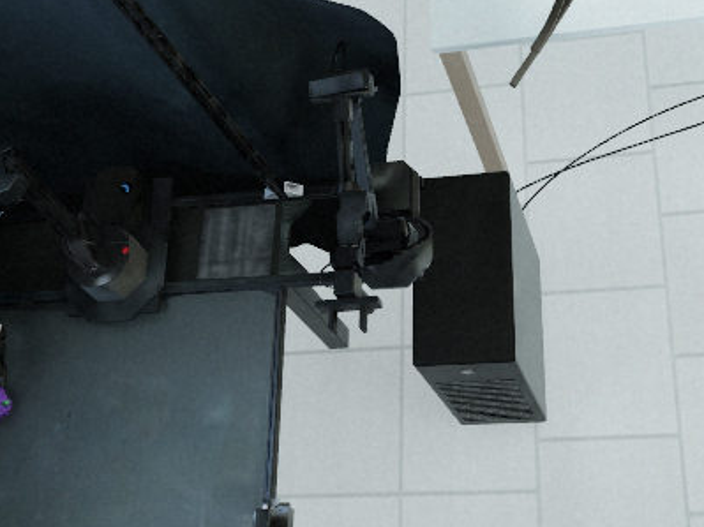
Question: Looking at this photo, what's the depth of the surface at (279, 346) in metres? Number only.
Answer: 2.07

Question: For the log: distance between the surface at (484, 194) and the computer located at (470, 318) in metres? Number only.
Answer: 0.26

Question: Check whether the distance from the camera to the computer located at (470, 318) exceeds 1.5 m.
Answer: Yes

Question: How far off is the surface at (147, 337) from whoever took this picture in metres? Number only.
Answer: 2.15

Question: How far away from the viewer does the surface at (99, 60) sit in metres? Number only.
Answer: 1.91

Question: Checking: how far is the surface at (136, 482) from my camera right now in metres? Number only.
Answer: 2.05

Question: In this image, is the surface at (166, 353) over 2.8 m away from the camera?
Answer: No

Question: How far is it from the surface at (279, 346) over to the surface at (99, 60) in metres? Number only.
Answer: 0.59

